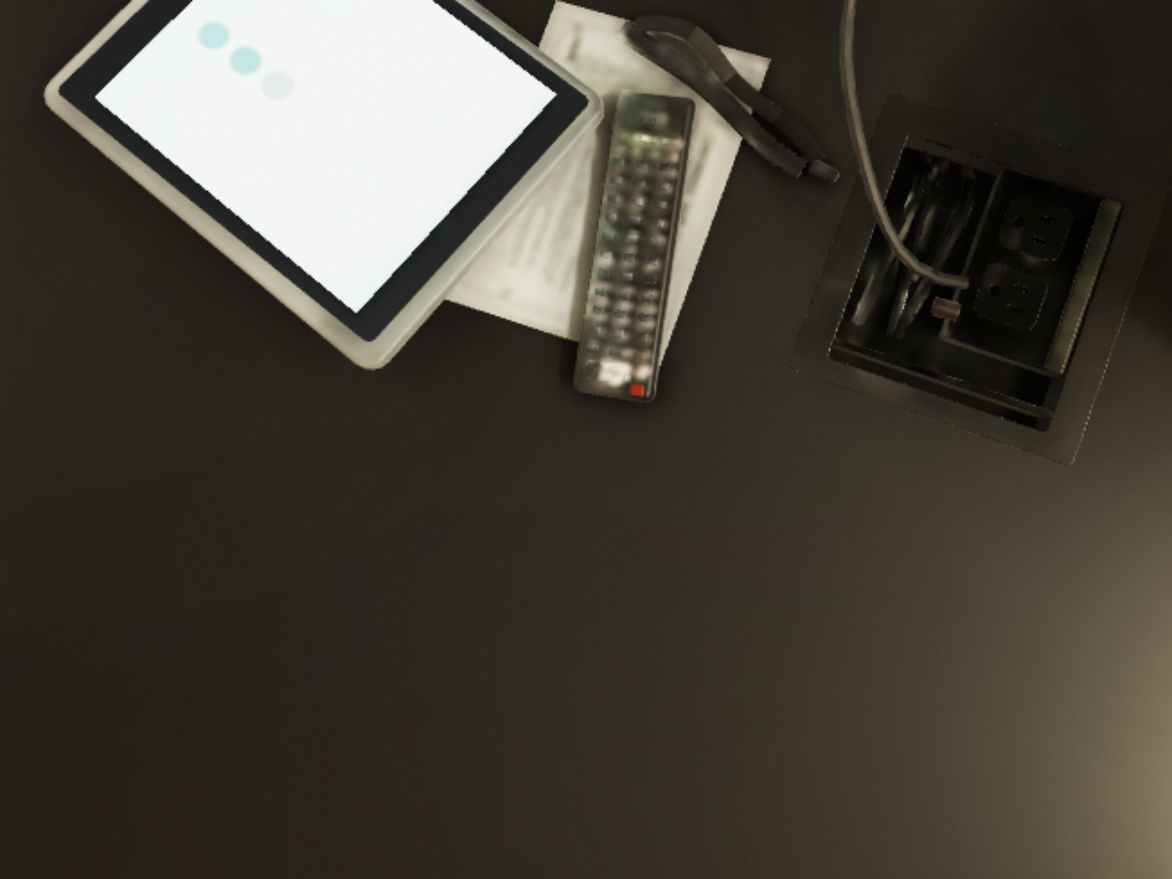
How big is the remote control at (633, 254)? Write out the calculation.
True size ≈ 17.4 cm
Edge pixels: (612, 397), (657, 93)
Size in pixels = √((657 − 612)² + (397 − 93)²) = 307 px
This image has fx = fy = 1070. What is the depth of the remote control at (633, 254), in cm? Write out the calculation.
Distance = focal length × true size ÷ size in pixels = 1070 × 17.4 ÷ 307 = 60.6 cm
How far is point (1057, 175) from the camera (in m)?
0.585
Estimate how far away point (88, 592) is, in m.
0.657
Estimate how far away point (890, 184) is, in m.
0.627
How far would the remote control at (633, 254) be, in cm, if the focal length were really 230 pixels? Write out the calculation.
Distance = focal length × true size ÷ size in pixels = 230 × 17.4 ÷ 307 = 13.0 cm
